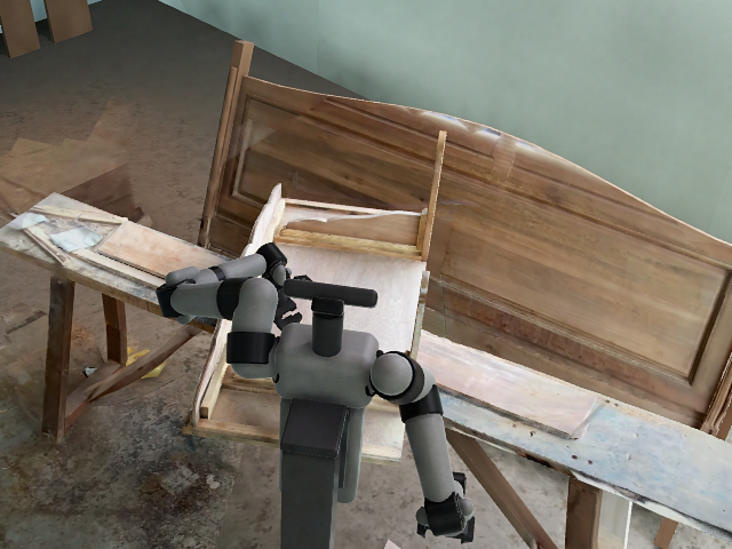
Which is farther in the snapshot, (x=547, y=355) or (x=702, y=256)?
(x=547, y=355)

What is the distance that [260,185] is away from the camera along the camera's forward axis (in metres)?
3.705

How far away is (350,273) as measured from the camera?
298.6 centimetres

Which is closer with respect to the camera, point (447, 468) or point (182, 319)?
point (447, 468)

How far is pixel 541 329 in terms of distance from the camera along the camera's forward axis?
10.878ft

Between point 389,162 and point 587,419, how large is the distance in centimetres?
122.0

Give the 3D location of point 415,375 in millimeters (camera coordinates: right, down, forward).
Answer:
(95, 193, 1940)

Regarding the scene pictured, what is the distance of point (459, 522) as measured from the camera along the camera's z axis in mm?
2015

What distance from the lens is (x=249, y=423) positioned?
8.179 ft

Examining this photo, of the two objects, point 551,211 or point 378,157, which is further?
point 378,157

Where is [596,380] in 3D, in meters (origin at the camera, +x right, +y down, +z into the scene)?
(0.737, 0.338, 3.254)

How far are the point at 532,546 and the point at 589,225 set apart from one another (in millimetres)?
990

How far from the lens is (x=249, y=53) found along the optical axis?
11.908ft

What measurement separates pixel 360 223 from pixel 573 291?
735mm

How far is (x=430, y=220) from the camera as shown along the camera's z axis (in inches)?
116.45

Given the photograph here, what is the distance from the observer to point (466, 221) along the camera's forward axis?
11.014ft

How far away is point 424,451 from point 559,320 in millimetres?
1356
